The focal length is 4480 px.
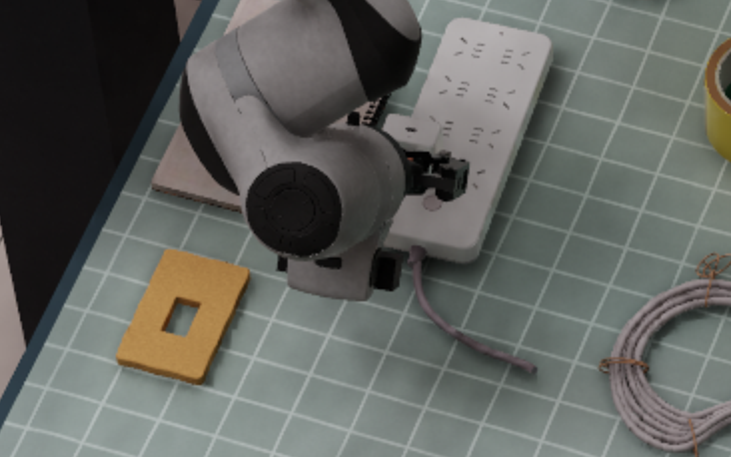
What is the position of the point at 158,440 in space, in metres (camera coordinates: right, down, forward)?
(-0.160, 0.164, 3.470)

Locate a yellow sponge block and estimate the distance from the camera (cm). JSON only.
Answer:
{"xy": [172, 280], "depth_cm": 354.8}

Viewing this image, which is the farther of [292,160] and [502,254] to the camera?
[502,254]

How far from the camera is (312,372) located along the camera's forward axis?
11.483 ft

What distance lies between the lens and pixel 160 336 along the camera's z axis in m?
3.516

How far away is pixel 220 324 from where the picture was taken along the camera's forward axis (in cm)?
351.9

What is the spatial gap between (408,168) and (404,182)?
0.152ft

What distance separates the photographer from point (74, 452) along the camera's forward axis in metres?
3.468

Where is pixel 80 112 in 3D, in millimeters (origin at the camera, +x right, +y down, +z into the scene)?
(-255, -104, 4023)

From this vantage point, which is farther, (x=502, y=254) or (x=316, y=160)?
(x=502, y=254)

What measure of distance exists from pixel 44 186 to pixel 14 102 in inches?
4.67

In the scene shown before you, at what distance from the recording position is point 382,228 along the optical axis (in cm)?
331.8

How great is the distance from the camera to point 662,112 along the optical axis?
11.920 feet

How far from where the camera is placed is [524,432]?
3.454m

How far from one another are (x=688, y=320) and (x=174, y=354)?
40.2 cm

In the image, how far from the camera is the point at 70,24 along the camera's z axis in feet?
12.862

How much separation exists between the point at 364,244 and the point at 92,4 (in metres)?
0.654
